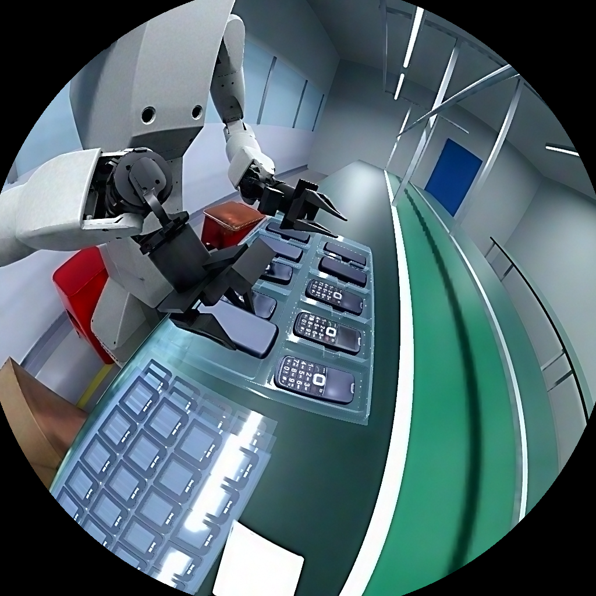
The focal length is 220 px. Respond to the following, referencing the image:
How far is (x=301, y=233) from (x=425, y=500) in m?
0.648

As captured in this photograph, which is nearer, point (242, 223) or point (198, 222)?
point (242, 223)

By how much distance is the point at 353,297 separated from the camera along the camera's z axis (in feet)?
1.440

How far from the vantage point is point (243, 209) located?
47.96 inches

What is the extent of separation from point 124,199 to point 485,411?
70.1 cm

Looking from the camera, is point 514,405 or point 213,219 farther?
point 213,219

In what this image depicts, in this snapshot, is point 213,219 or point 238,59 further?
point 213,219

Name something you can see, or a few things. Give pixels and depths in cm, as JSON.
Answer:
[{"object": "black keypad phone", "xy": [326, 336], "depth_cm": 35.1}]

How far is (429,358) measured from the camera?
39.5cm

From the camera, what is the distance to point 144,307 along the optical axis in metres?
0.612

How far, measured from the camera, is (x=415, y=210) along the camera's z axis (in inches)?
51.71

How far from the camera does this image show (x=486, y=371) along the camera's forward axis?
0.406m

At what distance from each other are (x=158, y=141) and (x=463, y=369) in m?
0.803

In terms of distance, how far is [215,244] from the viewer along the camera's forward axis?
1184mm

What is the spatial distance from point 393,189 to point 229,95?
169.5 cm

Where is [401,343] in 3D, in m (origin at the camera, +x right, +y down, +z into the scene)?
(0.214, 0.093, 0.406)

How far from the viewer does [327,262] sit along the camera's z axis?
0.501 metres

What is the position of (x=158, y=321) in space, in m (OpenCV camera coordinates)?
(-0.473, 0.080, 0.630)
